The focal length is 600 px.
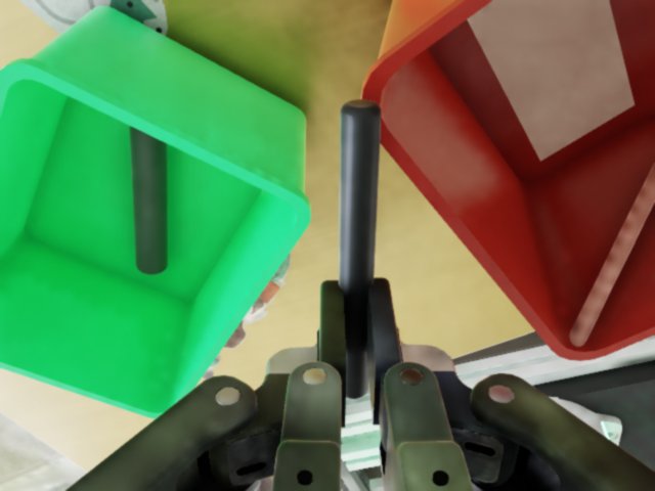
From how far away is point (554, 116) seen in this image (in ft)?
0.83

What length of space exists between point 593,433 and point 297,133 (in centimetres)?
15.7

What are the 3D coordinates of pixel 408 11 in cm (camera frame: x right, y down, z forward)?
(2.4, -6.9, 17.6)

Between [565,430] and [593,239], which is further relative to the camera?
[593,239]

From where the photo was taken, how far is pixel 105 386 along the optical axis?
26.8 cm

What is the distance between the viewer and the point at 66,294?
0.950 feet

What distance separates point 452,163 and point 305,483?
124 millimetres

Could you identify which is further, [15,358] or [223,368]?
[223,368]

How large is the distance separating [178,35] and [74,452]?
0.32 metres

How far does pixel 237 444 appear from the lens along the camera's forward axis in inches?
4.91

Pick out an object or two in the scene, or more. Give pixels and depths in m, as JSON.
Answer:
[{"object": "pinkish-brown rod", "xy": [634, 224], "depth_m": 0.215}, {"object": "dark grey marker", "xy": [153, 167], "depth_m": 0.255}]

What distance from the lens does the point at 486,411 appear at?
0.12 m

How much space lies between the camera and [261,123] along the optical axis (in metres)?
0.23

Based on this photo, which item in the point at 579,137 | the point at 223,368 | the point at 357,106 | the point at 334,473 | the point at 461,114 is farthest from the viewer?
the point at 223,368

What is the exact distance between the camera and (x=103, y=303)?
0.30m

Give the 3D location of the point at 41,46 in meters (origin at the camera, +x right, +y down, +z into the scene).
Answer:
(-0.116, -0.081, 0.242)

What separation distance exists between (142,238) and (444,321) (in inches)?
6.66

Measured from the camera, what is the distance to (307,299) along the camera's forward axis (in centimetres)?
32.7
